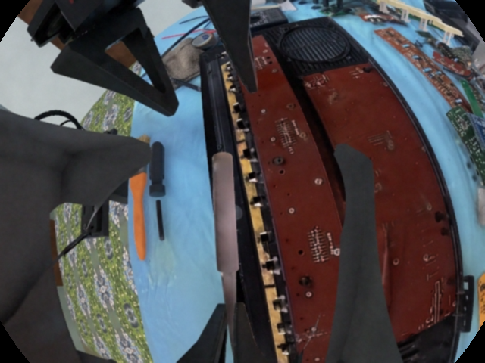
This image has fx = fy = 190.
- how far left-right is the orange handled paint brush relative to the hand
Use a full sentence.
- For the fingers to line up with the orange handled paint brush, the hand should shift 131 millimeters to the left.
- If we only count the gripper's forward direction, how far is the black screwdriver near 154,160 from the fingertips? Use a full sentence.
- The axial distance from the jaws to the black screwdriver near 154,160 is 154 millimeters.
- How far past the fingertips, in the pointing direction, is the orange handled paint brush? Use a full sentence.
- Moving straight along its axis, the tool tip reaches the level of the orange handled paint brush after 156 millimeters.
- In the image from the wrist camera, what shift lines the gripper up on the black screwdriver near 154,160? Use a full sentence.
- Relative to where the gripper currently aims, the black screwdriver near 154,160 lies 103 millimeters to the left and 53 millimeters up.
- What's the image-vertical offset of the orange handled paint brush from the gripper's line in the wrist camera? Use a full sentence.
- From the hand camera's perspective, the orange handled paint brush is offset from the gripper centerline by 24 millimeters up.
